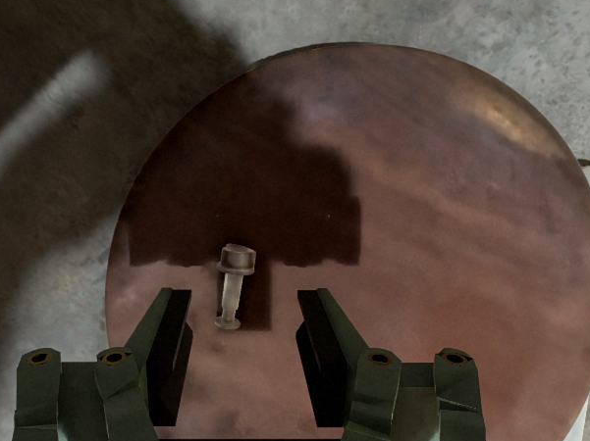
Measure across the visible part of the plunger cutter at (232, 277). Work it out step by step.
Real size ≈ 4.4 cm
Edges: (219, 326), (241, 245)
Apparent size = sqrt((241 - 219)^2 + (326 - 245)^2) = 84 px
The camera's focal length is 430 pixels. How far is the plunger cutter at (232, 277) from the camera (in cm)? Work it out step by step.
Depth = focal length * real size / apparent size = 430 * 4.4 / 84 = 22.5 cm
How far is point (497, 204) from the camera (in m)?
0.23
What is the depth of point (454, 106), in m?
0.23
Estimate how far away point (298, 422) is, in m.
0.24
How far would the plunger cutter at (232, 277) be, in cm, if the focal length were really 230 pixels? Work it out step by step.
Depth = focal length * real size / apparent size = 230 * 4.4 / 84 = 12.0 cm
